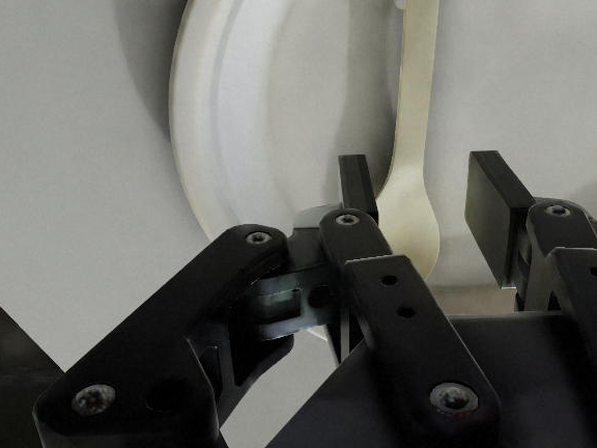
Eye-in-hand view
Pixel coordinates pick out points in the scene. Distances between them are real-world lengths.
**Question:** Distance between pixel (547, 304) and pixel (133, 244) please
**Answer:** 8 in

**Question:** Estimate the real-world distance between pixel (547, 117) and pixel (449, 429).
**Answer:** 7 in

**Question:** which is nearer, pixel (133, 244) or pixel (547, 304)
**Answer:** pixel (547, 304)

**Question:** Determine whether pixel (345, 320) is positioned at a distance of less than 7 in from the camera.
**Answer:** yes

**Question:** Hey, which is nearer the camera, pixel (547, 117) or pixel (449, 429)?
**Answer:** pixel (449, 429)

